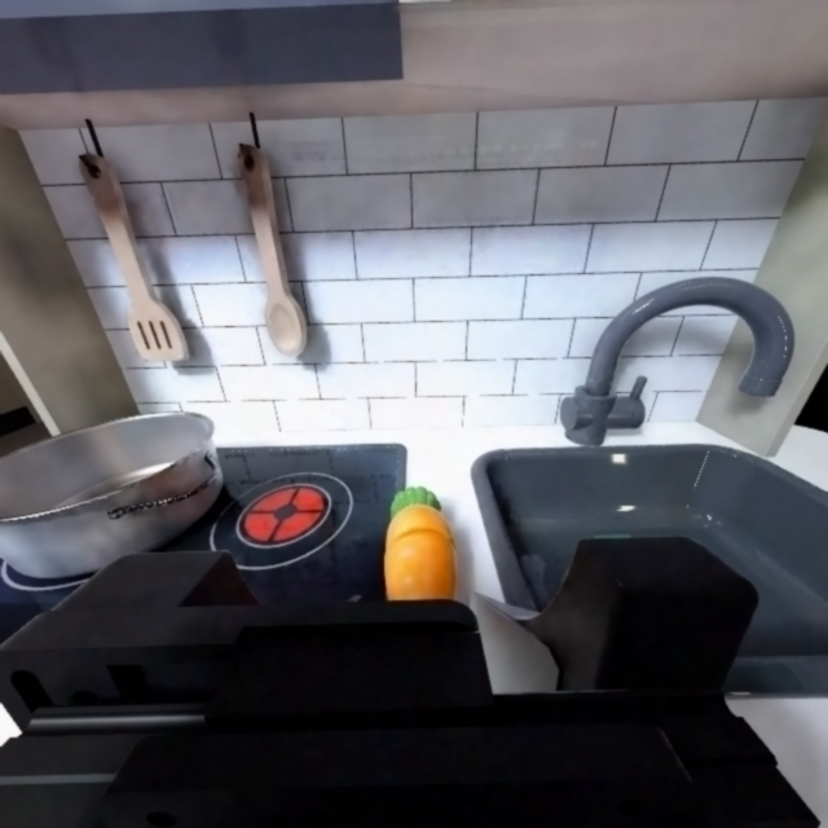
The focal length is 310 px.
For the tool tip to get to the silver metal pot at [104, 515], move it 161 millimetres left, 31 millimetres up and 24 millimetres forward.
To line the gripper up with the tap spout at [775, 316], it needs to move 250 millimetres right.
The horizontal and vertical correction to target the wooden slotted spatula at [153, 337] is 227 millimetres left and 110 millimetres up.
To bring the tool in line with the wooden spoon at [278, 315], nudge it left.
